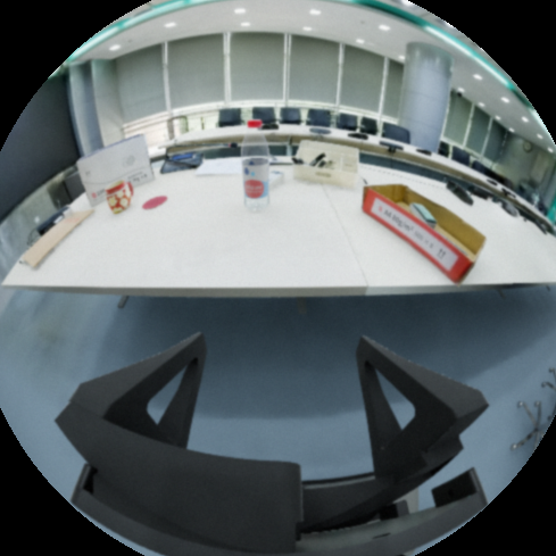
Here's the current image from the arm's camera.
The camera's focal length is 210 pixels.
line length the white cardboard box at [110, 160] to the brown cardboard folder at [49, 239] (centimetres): 39.8
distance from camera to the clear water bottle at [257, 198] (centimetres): 48.7
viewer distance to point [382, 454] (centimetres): 6.5
